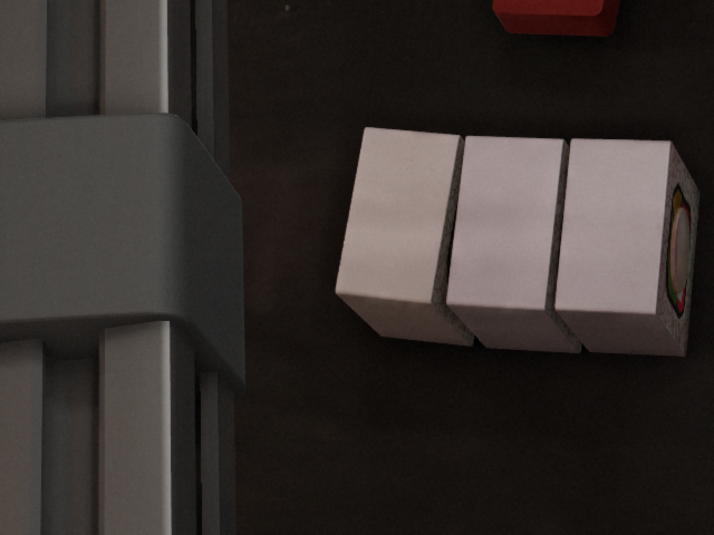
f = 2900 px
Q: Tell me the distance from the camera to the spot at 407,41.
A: about 648 millimetres
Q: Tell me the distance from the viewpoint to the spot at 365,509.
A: about 621 millimetres
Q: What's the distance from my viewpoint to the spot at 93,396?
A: about 269 millimetres
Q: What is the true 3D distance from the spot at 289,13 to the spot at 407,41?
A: about 29 millimetres
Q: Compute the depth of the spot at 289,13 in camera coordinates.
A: about 658 millimetres
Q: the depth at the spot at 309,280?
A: about 639 millimetres
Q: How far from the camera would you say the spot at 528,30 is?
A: about 626 millimetres
